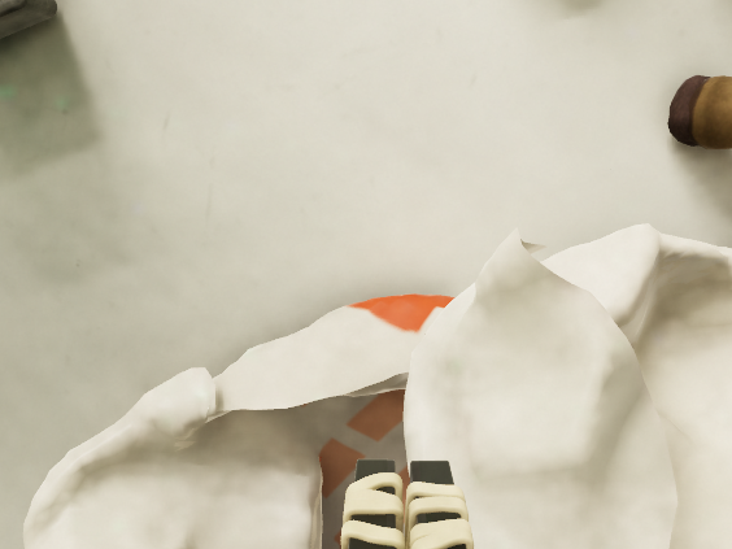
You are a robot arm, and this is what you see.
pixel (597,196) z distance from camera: 12.4 in
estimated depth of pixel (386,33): 11.5 in
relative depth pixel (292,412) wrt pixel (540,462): 5.2 in
